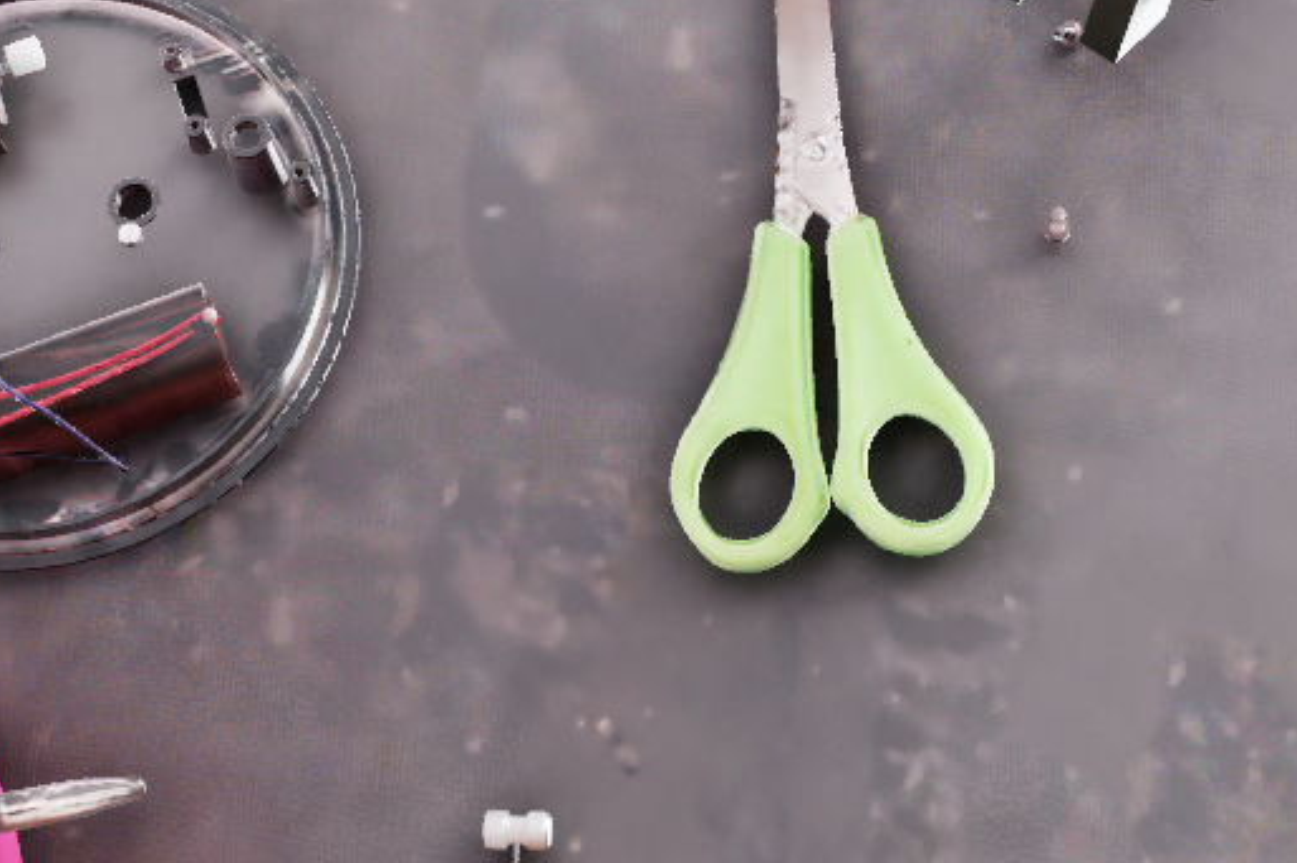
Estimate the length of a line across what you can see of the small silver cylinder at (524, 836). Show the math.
True size ≈ 1.2 cm
Opposite edges: (484, 836), (552, 836)
Size in pixels = 552 − 484 = 68 px
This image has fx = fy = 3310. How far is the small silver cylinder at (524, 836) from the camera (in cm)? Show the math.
Distance = focal length × true size / size in pixels = 3310 × 1.2 / 68 = 58.4 cm
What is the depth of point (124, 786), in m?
0.541
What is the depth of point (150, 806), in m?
0.569
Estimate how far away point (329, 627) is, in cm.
58.0
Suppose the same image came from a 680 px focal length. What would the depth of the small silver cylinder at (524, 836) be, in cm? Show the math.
Distance = focal length × true size / size in pixels = 680 × 1.2 / 68 = 12.0 cm
